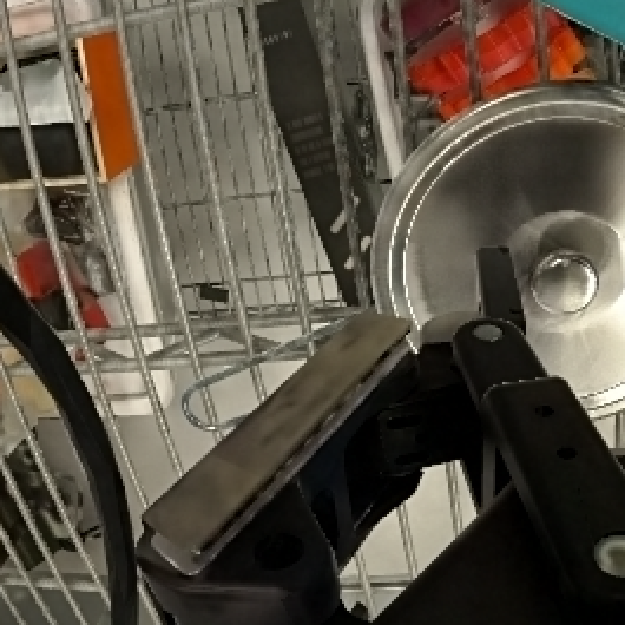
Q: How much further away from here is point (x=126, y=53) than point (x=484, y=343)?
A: about 8.7 centimetres
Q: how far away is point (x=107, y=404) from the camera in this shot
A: about 26.1 centimetres
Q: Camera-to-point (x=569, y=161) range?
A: about 16.7 centimetres
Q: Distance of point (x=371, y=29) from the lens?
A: about 61.2 centimetres
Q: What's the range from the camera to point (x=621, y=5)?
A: about 12.8 centimetres
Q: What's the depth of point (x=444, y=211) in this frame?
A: about 17.9 centimetres
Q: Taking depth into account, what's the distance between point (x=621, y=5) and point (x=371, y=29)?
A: about 51.9 centimetres
